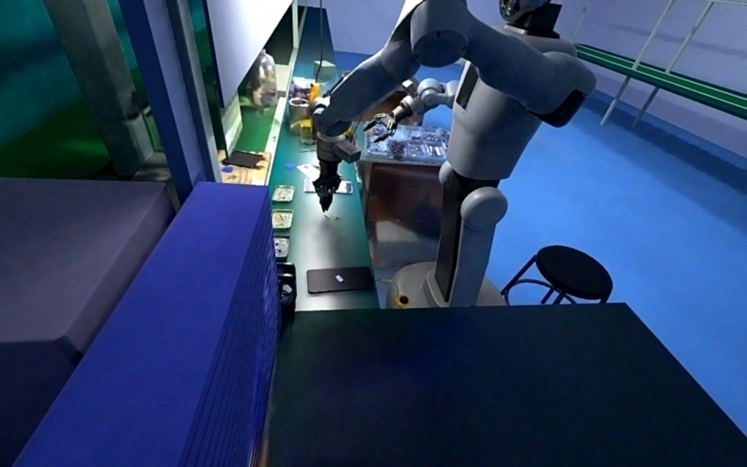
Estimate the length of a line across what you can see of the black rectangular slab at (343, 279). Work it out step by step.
Physical size ≈ 16.4 cm
Edges: (307, 282), (372, 277)
Apparent size = √((372 - 307)² + (282 - 277)²) = 65 px
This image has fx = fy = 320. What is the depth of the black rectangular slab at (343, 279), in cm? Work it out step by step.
Depth = focal length × physical size / apparent size = 320 × 16.4 / 65 = 80.7 cm
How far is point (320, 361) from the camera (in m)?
0.652
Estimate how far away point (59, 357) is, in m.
0.287
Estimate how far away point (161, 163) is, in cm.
108.0
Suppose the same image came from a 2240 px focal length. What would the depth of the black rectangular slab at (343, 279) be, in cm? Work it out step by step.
Depth = focal length × physical size / apparent size = 2240 × 16.4 / 65 = 565.2 cm
